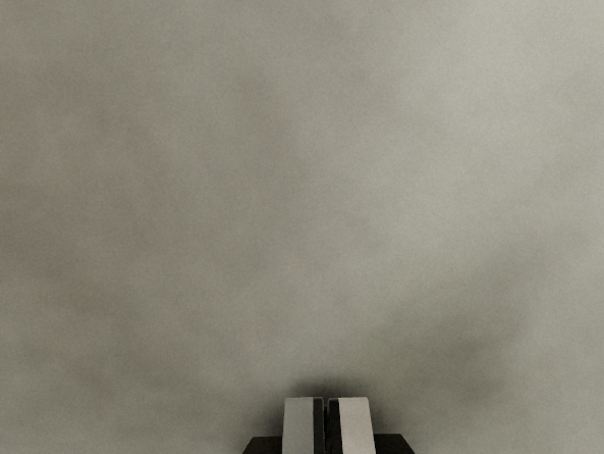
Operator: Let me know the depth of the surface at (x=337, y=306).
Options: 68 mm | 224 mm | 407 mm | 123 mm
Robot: 123 mm
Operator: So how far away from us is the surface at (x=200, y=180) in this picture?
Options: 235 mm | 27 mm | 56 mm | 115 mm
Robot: 115 mm
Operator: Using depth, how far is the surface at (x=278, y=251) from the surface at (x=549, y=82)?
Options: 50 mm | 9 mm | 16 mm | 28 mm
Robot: 50 mm
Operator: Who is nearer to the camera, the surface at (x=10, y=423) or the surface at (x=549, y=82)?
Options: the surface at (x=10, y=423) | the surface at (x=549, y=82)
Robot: the surface at (x=549, y=82)
